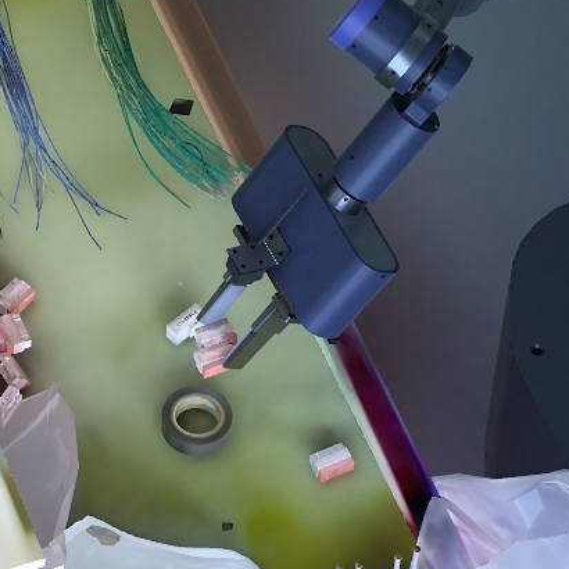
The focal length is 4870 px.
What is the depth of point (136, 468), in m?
4.025
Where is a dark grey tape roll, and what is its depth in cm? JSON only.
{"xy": [213, 442], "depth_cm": 402.0}
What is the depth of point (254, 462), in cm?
402.7
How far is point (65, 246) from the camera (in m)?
4.156
